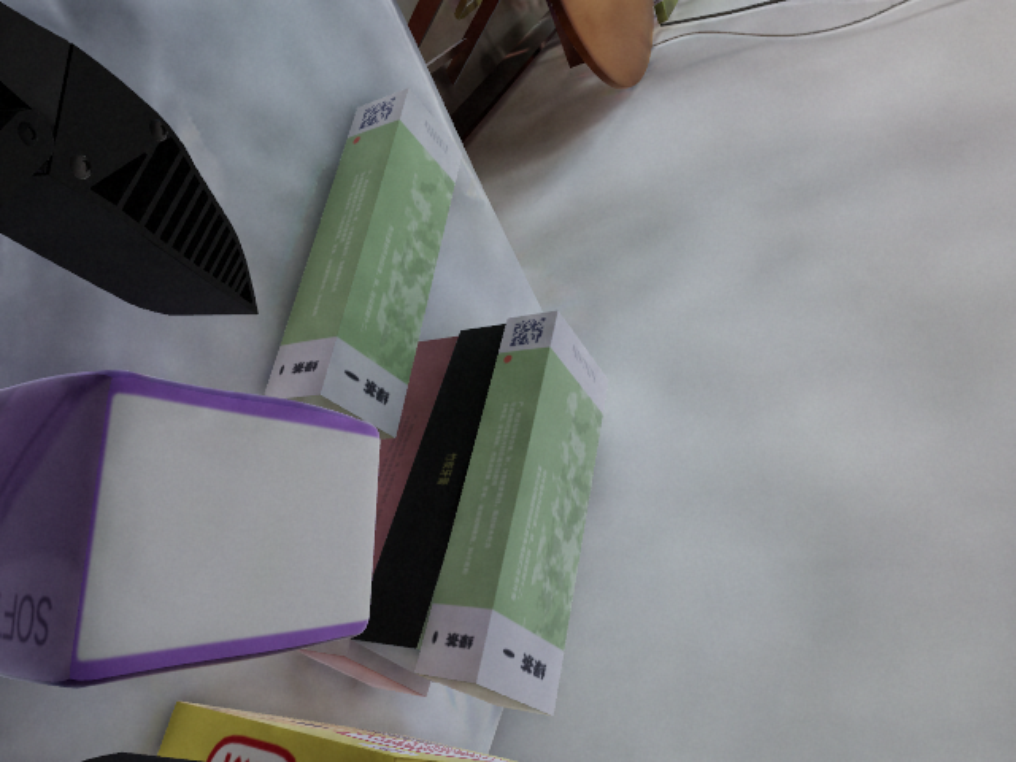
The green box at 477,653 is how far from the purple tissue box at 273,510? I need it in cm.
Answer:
13.4 centimetres
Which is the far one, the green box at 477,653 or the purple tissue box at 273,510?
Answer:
The green box
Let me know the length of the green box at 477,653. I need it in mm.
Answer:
187 millimetres
